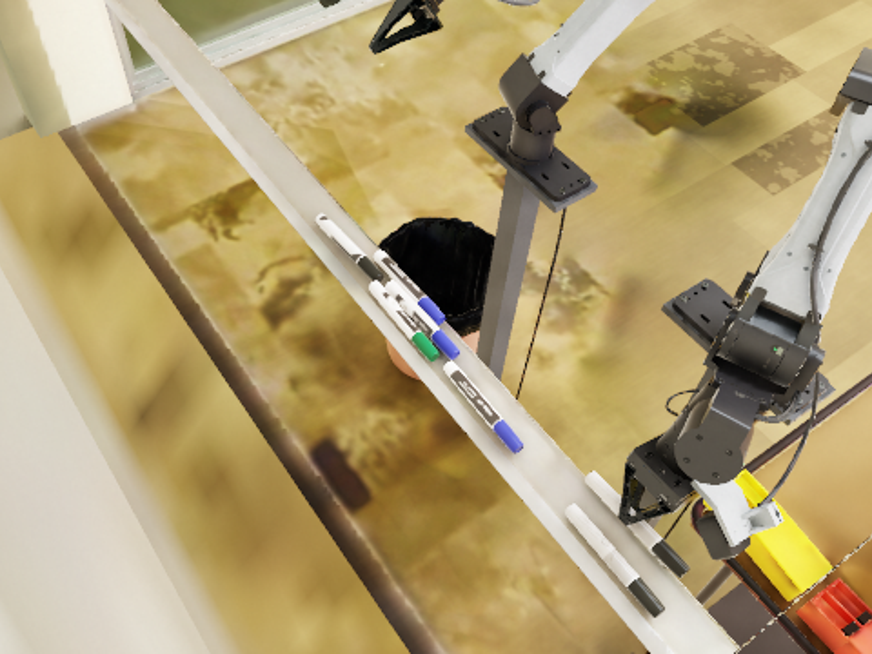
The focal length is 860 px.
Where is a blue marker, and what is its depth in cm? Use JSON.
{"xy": [455, 373], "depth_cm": 103.9}
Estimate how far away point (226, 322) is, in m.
2.11
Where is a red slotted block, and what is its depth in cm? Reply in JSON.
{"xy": [838, 607], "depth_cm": 92.5}
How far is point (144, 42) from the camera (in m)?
1.46
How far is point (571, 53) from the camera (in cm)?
111.5
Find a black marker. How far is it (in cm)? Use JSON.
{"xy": [596, 540], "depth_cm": 91.3}
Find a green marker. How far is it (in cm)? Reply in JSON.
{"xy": [402, 320], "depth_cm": 108.6}
